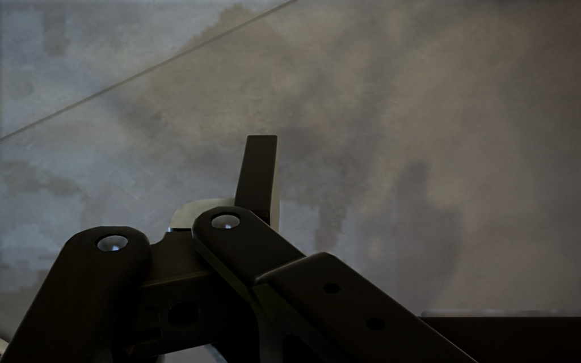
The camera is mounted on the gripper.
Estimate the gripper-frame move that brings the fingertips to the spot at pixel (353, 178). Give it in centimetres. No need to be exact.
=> 1 cm to the left, 6 cm down and 10 cm forward from the fingertips.
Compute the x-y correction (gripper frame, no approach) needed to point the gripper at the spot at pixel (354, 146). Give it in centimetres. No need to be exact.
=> The in-plane displacement from the gripper axis to the spot at pixel (354, 146) amounts to 1 cm to the left and 4 cm down.
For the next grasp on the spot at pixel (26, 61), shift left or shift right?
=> Confirmed: left.
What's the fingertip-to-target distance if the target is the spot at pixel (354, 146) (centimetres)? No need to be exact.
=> I estimate 11 cm.
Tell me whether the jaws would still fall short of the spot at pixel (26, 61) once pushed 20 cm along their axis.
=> no
